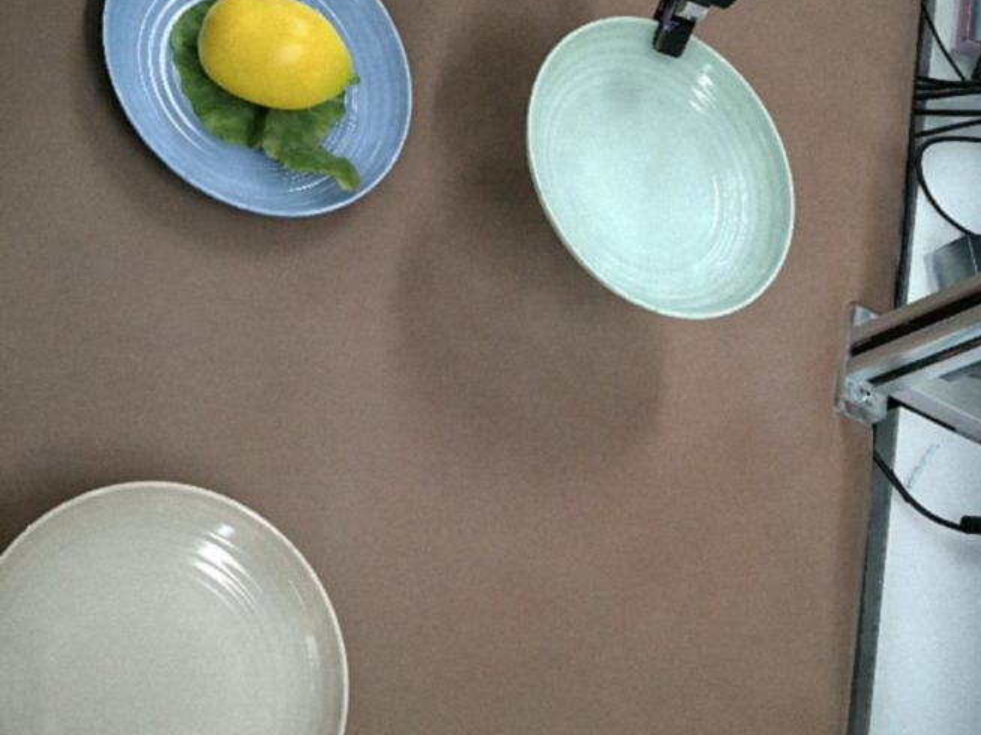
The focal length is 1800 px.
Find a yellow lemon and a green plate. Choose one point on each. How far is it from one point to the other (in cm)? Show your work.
Yellow lemon: pixel (288, 45), depth ≈ 103.9 cm
Green plate: pixel (711, 218), depth ≈ 114.7 cm
Offset in the image plane ≈ 26.9 cm
Depth offset = 114.7 − 103.9 = 10.8 cm
Straight-line distance = √(offset in the image plane² + depth offset²) = √(26.9² + 10.8²) = 29.0 cm
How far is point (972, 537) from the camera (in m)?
1.336
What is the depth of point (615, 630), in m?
1.121
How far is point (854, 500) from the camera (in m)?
1.266
